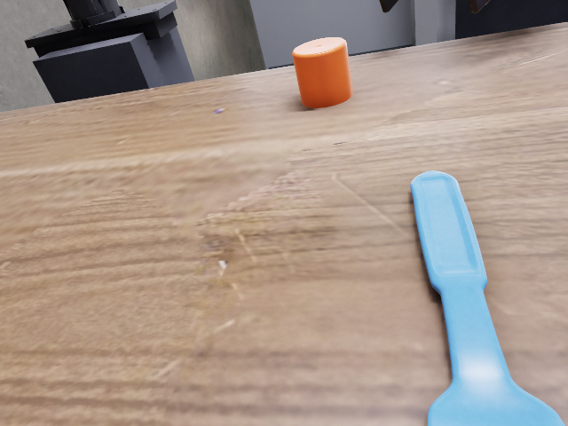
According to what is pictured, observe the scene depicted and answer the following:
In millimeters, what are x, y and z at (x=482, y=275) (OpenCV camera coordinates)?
(46, 15, 98)

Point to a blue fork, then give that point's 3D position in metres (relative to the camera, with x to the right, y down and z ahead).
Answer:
(482, 400), at (0.037, 0.035, 0.078)

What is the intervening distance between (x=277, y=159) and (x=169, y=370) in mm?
100

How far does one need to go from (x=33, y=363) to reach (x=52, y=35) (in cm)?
55.5

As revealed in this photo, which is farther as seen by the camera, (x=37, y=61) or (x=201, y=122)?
(x=37, y=61)

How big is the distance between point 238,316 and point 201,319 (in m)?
0.010

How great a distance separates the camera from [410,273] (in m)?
0.110

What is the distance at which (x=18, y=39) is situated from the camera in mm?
1024

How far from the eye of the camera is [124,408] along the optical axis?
0.096 m

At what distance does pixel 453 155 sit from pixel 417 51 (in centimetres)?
12.3

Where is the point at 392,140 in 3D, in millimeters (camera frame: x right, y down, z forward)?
(44, -29, 169)

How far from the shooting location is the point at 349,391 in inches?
3.46

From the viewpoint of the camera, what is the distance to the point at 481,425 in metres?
0.075

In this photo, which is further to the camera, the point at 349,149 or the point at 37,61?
the point at 37,61

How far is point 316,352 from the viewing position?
97 mm

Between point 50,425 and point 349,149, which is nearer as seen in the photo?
point 50,425

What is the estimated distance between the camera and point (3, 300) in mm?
139

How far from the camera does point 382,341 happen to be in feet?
0.315
